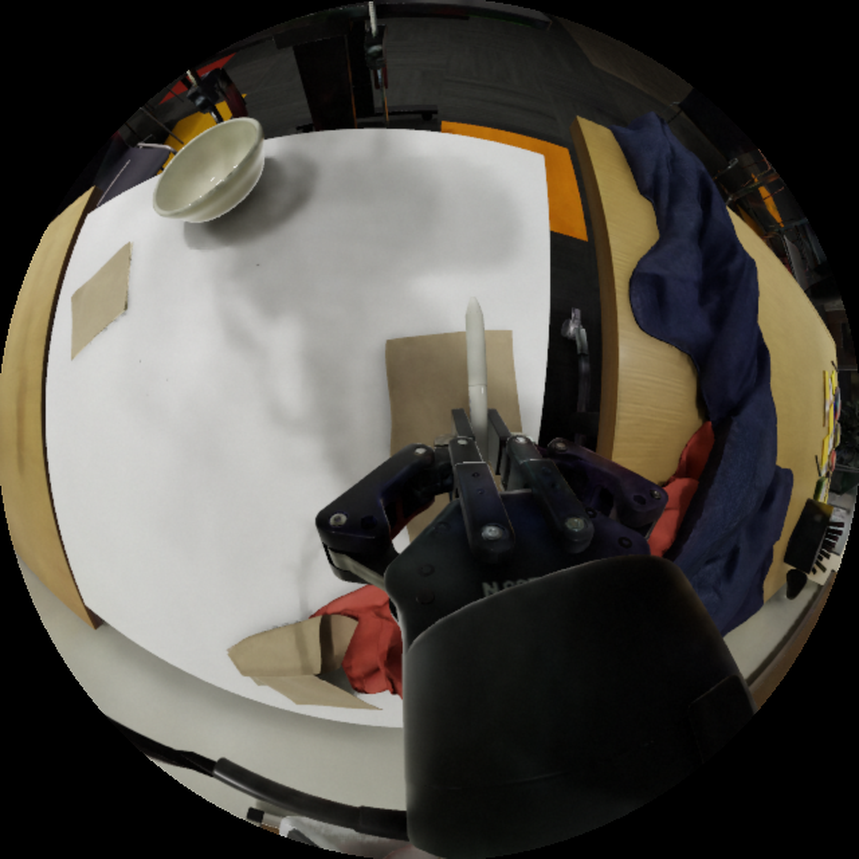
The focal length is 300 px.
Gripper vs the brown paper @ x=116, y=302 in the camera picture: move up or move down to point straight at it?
up

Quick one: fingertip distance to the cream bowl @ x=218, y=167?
39.5 centimeters

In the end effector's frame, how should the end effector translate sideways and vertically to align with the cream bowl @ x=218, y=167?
25.8 centimeters to the left / 25.9 centimeters up

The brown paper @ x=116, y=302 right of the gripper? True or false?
false

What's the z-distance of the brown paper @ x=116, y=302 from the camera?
19.4 centimeters

